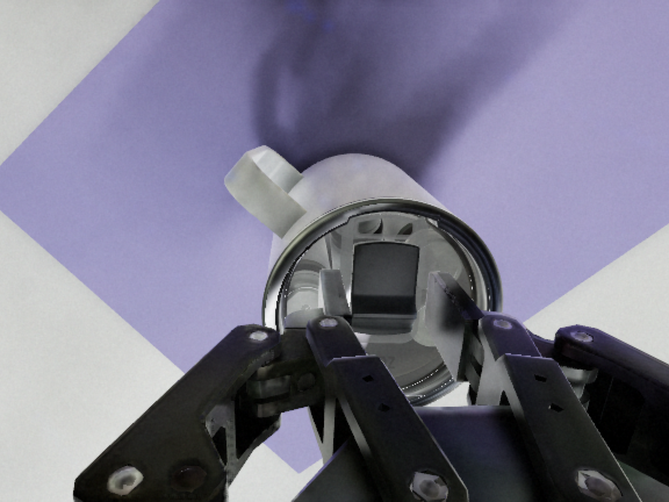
### Looking at this photo, what's the depth of the white mug at x=259, y=181 (cm)?
16.2 centimeters

### Estimate how far from the lens the surface at x=549, y=164 is. I need it in cm.
25.5 centimeters

### Tell me the distance from the viewpoint to the surface at x=624, y=26. I need it in cm.
23.3 centimeters

### hey which is further back, the surface at x=590, y=30 or the surface at x=380, y=242
the surface at x=590, y=30

### Depth-wise, the surface at x=138, y=37 or the surface at x=150, y=266: which comes first?
the surface at x=138, y=37

### What distance separates the surface at x=132, y=191 from the camera (cm)?
24.1 centimeters

### What's the straight distance from the surface at x=624, y=26 over to the white mug at x=259, y=181 (cm)?
20.1 centimeters

